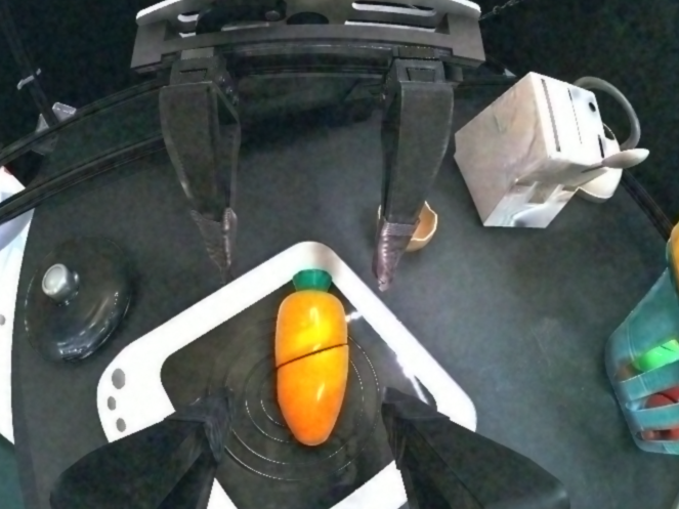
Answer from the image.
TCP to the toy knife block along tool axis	4.0 in
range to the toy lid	7.5 in
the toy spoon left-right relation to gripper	Right
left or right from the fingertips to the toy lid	Left
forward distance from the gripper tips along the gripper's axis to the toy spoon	1.3 in
